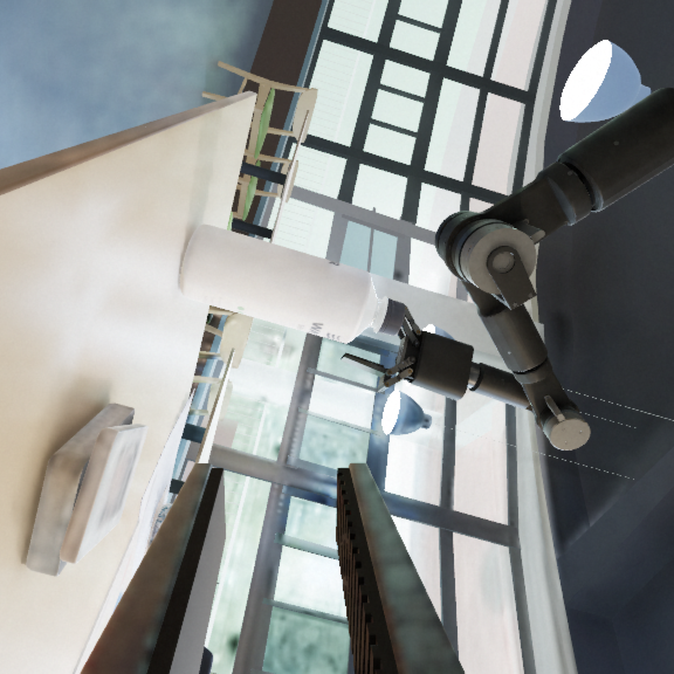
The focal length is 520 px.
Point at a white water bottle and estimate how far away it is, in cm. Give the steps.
Location: (274, 282)
Endpoints: (183, 257), (384, 314)
Size in pixels = √((384 − 183)² + (314 − 257)²) = 209 px
Actual size ≈ 17.7 cm
Distance = focal length × actual size / size in pixels = 520 × 17.7 / 209 = 44.0 cm
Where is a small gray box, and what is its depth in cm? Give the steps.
Location: (41, 556)
Endpoints: (30, 570), (107, 405)
Size in pixels = √((107 − 30)² + (570 − 405)²) = 182 px
Actual size ≈ 9.2 cm
Distance = focal length × actual size / size in pixels = 520 × 9.2 / 182 = 26.3 cm
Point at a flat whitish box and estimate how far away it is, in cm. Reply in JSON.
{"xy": [116, 444], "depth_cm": 24.7}
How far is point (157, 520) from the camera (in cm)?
77.6
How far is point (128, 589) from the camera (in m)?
0.09
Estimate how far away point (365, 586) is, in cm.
8.6
